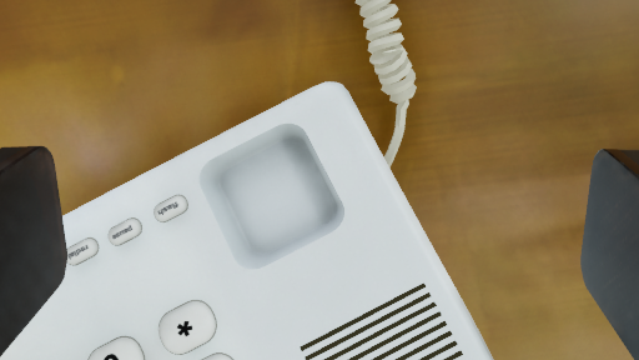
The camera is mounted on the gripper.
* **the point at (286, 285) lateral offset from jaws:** 0.016 m to the left
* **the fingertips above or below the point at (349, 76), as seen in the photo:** below
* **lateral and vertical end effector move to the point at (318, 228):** 0.006 m to the left / 0.057 m down
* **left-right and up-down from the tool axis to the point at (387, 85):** 0.019 m to the right / 0.011 m down
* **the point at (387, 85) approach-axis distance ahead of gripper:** 0.113 m
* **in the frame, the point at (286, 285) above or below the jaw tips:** below
